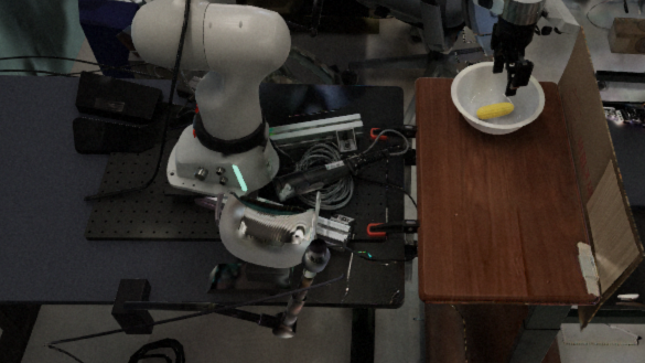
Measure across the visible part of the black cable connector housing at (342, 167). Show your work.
Real size ~ 25.1 cm
Endpoints: (275, 190), (389, 152)
Apparent size = sqrt((389 - 275)**2 + (190 - 152)**2) = 120 px
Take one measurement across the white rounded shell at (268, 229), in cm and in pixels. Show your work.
Real size ~ 17.0 cm
Endpoints: (219, 230), (316, 229)
Apparent size = sqrt((316 - 219)**2 + (230 - 229)**2) = 97 px
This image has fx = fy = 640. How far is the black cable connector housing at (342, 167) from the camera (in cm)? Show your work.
Depth = focal length * real size / apparent size = 640 * 25.1 / 120 = 133.9 cm
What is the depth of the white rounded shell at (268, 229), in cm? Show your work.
Depth = focal length * real size / apparent size = 640 * 17.0 / 97 = 112.2 cm
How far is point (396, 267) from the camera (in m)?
1.291
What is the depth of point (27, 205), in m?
1.324
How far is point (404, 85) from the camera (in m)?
2.626
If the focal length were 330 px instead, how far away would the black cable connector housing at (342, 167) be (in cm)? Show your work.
Depth = focal length * real size / apparent size = 330 * 25.1 / 120 = 69.0 cm
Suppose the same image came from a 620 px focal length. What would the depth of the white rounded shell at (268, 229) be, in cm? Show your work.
Depth = focal length * real size / apparent size = 620 * 17.0 / 97 = 108.7 cm
